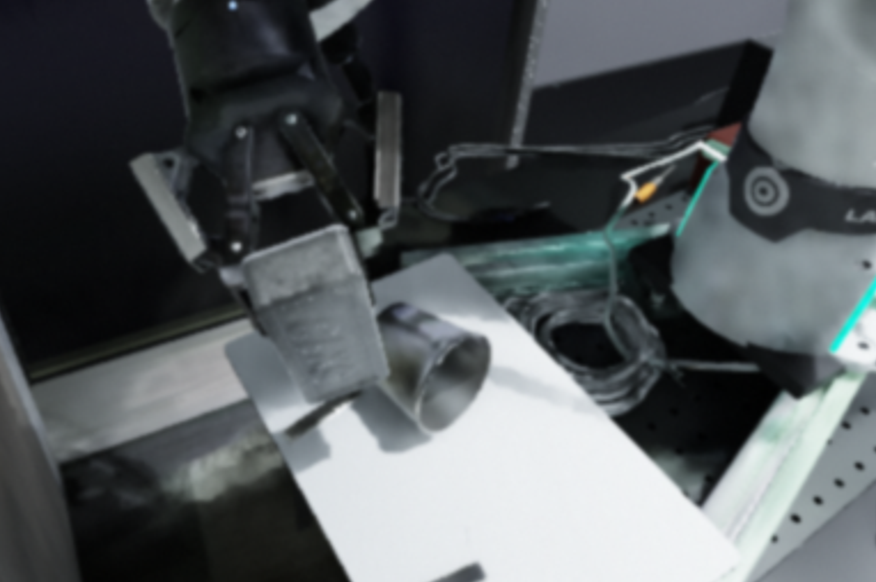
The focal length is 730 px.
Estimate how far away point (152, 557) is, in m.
1.22
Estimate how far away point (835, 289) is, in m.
0.50
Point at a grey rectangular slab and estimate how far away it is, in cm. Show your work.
Location: (324, 342)
Endpoints: (268, 334), (368, 299)
Span in the image = sqrt((368 - 268)**2 + (334 - 299)**2) = 106 px
Physical span ~ 4.9 cm
Depth = focal length * physical span / span in the image = 730 * 4.9 / 106 = 33.7 cm
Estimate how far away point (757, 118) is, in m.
0.50
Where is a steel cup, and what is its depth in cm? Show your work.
Location: (429, 354)
Endpoints: (404, 409), (442, 318)
Span in the image = sqrt((442 - 404)**2 + (409 - 318)**2) = 99 px
Physical span ~ 6.3 cm
Depth = focal length * physical span / span in the image = 730 * 6.3 / 99 = 46.5 cm
